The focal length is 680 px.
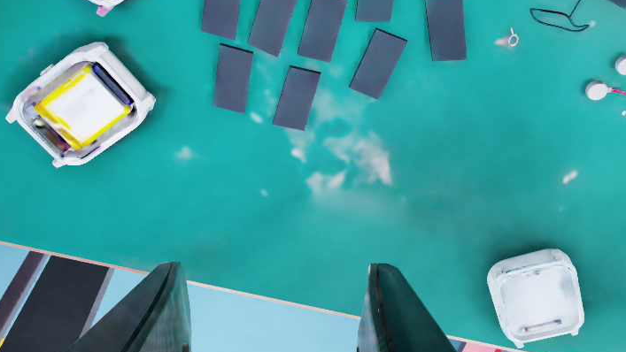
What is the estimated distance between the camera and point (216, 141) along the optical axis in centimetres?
27.6

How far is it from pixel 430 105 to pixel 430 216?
0.173 feet

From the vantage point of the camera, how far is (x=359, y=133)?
0.273 m

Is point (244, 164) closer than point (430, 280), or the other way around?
point (244, 164)

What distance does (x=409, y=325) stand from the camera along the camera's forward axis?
8.1 cm

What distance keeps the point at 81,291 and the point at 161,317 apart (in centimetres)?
43.0

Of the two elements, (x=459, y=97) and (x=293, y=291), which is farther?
(x=293, y=291)

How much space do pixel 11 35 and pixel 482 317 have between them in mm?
237

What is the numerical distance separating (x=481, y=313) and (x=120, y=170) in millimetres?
177

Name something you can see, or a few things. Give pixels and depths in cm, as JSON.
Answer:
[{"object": "empty white watch case", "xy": [533, 306], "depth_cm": 30.2}]

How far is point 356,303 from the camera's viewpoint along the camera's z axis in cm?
32.0

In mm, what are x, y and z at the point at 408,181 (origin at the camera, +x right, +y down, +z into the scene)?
(40, 2, 284)

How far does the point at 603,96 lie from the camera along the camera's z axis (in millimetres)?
258

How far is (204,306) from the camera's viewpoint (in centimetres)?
132.3

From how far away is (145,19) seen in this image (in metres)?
0.249

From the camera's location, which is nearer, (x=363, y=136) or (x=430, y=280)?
(x=363, y=136)

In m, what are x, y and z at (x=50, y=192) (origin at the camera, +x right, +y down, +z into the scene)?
(-0.112, 0.007, 0.290)

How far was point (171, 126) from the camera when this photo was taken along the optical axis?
0.894ft
